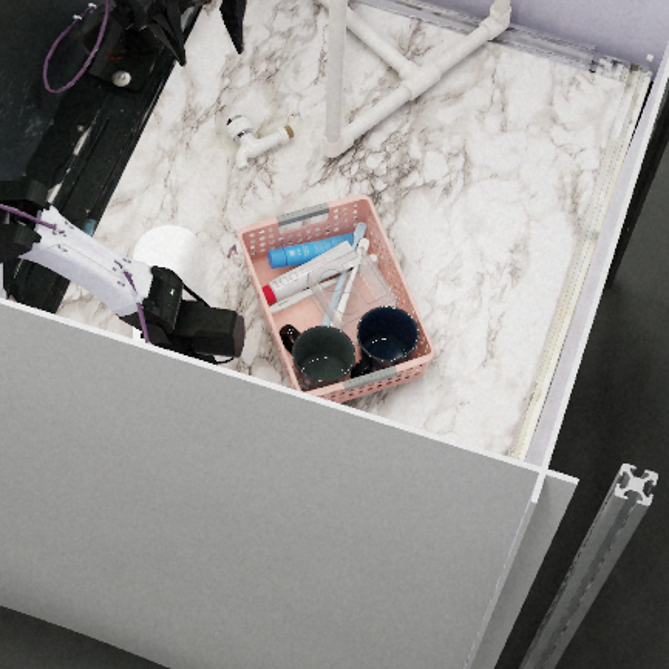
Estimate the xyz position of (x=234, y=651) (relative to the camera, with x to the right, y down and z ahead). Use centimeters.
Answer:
(-12.8, 40.4, 201.5)

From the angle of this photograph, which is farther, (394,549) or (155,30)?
(155,30)

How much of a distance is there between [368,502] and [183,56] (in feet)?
3.202

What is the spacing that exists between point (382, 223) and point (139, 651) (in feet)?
2.475

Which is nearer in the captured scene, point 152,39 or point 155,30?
point 155,30

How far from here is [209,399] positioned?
1.366 m

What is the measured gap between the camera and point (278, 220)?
7.756 ft

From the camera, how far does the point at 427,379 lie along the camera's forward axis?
7.695 feet

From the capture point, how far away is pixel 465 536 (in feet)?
4.740

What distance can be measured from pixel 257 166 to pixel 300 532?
1.047m

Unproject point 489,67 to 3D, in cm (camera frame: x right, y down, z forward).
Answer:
(25.3, -43.7, 261.2)

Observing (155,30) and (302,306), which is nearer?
(155,30)

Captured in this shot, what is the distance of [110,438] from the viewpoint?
4.984 feet

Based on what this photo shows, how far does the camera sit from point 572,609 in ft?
5.064

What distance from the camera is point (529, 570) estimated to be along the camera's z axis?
4.809 feet

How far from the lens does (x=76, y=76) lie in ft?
8.070

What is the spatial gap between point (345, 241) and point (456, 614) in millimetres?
907
